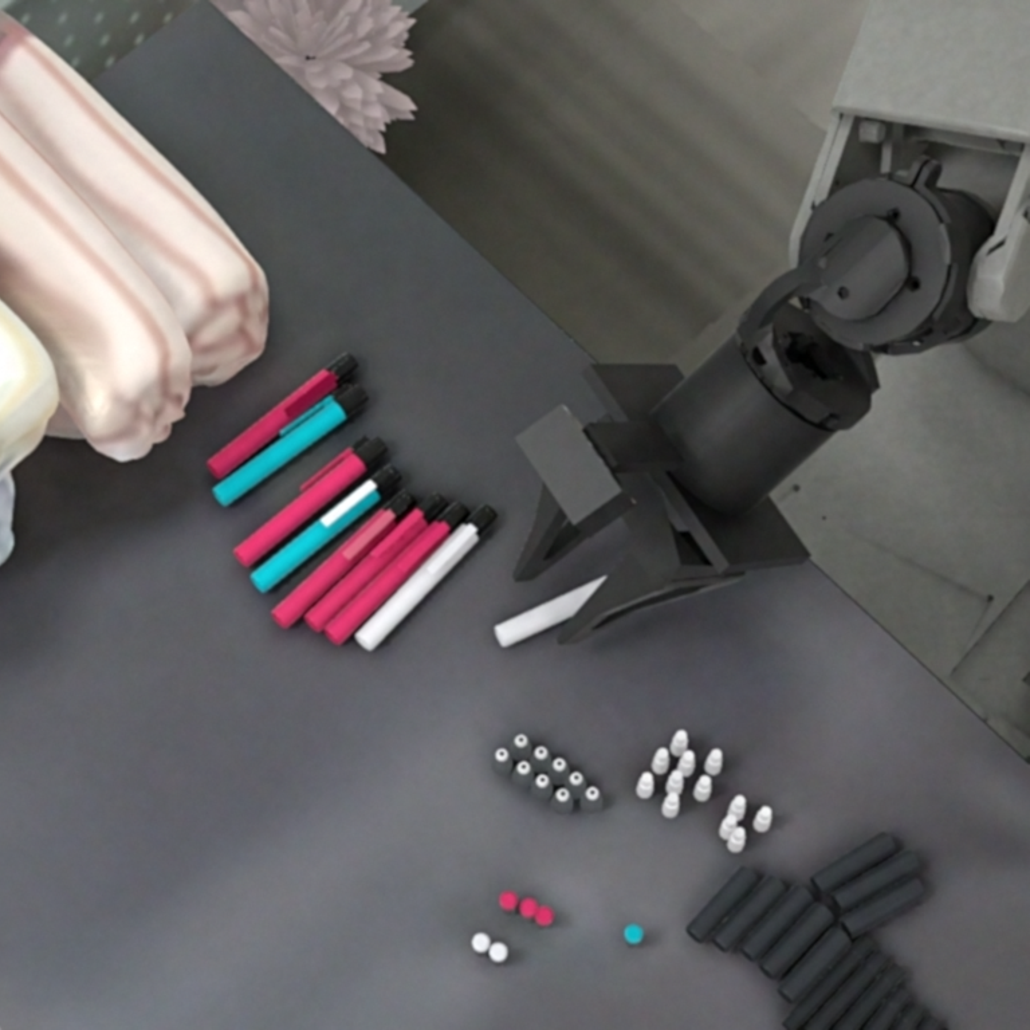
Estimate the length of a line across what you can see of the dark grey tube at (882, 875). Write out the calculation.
Real size ≈ 3.8 cm
Endpoints: (834, 904), (915, 857)
Size in the image = √((915 - 834)² + (904 - 857)²) = 94 px
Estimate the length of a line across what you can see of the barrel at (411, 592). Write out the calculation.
Real size ≈ 8.4 cm
Endpoints: (361, 644), (493, 508)
Size in the image = √((493 - 361)² + (644 - 508)²) = 190 px
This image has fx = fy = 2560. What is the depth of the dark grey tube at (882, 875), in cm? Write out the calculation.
Distance = focal length · real size / size in the image = 2560 · 3.8 / 94 = 103.5 cm
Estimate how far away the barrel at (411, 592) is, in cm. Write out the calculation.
Distance = focal length · real size / size in the image = 2560 · 8.4 / 190 = 113.2 cm
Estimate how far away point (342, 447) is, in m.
1.149
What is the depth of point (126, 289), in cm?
106.7
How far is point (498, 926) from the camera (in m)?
1.056
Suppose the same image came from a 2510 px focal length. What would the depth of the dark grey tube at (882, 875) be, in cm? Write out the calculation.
Distance = focal length · real size / size in the image = 2510 · 3.8 / 94 = 101.5 cm
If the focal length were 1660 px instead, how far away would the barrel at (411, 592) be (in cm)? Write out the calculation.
Distance = focal length · real size / size in the image = 1660 · 8.4 / 190 = 73.4 cm
